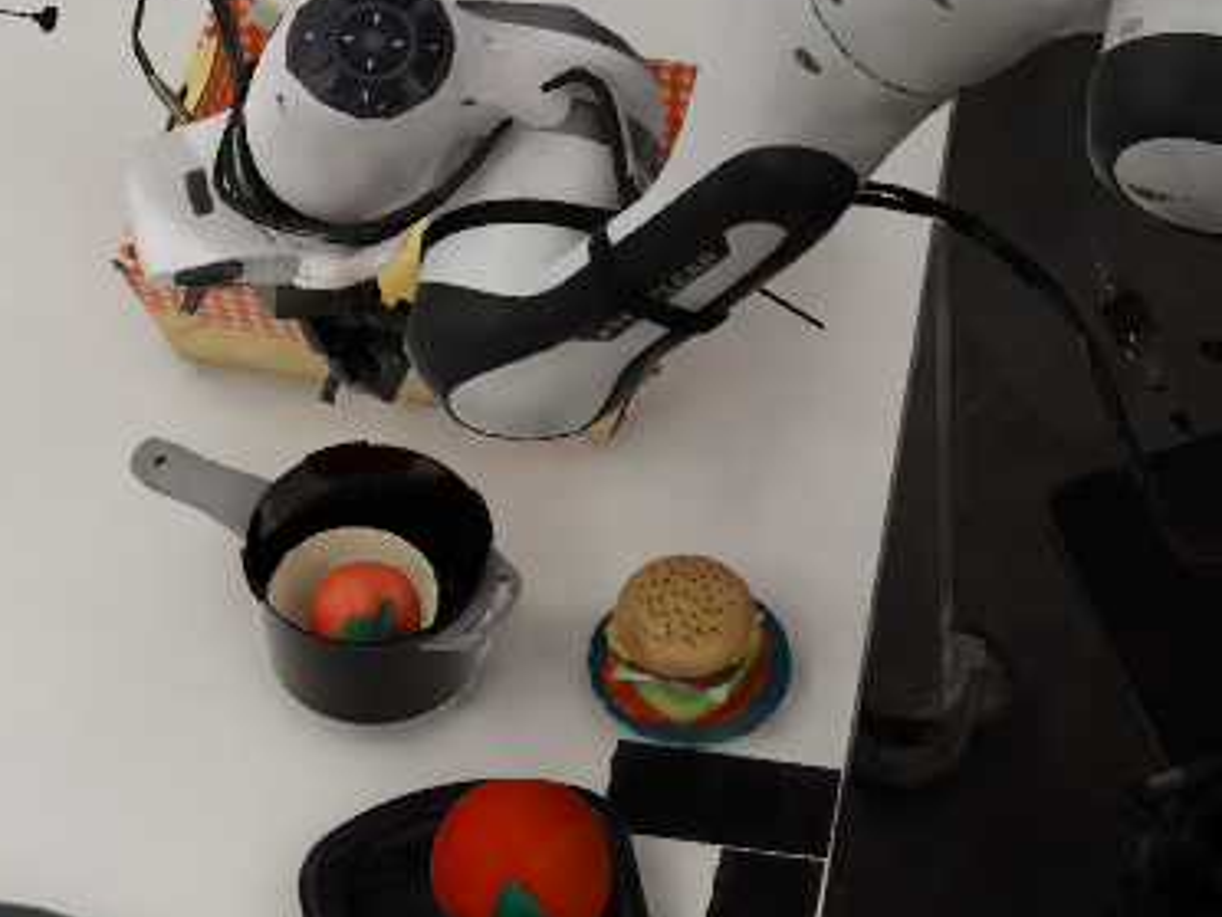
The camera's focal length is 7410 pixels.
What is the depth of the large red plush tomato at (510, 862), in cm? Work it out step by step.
Actual size ≈ 8.1 cm
Edge pixels: (431, 862), (610, 862)
Size in the image = 610 − 431 = 179 px
Distance from the camera = focal length × actual size ÷ size in the image = 7410 × 8.1 ÷ 179 = 335.3 cm
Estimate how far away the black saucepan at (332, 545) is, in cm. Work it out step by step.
Actual size ≈ 11.6 cm
Edge pixels: (253, 602), (446, 465)
Size in the image = √((446 − 253)² + (602 − 465)²) = 237 px
Distance from the camera = focal length × actual size ÷ size in the image = 7410 × 11.6 ÷ 237 = 362.7 cm
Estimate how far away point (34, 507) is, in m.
3.57
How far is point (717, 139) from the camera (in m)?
3.00
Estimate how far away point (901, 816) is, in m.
4.33
